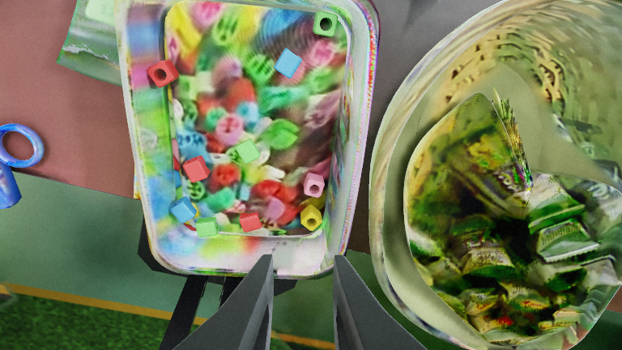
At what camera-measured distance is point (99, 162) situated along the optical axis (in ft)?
0.866

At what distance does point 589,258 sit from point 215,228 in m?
0.255

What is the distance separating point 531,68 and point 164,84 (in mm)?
247

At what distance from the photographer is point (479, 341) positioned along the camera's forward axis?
25.6 centimetres

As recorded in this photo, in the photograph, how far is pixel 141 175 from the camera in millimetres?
186

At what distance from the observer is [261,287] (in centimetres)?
8.4

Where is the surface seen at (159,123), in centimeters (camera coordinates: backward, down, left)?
(-19.7, -2.9, 8.7)

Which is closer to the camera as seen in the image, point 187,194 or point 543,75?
point 187,194

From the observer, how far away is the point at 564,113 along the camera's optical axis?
253 millimetres

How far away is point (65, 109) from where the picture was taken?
0.247 m

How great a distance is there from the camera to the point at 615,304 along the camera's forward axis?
0.357 metres

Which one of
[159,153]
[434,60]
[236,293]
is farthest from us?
[159,153]

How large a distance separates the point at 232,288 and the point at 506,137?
2.636 ft

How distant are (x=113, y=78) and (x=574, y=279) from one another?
333 millimetres

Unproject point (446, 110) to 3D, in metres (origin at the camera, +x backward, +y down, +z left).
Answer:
(-0.260, -0.049, -0.103)

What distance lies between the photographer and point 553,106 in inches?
10.12

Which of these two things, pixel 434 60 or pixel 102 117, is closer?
pixel 434 60
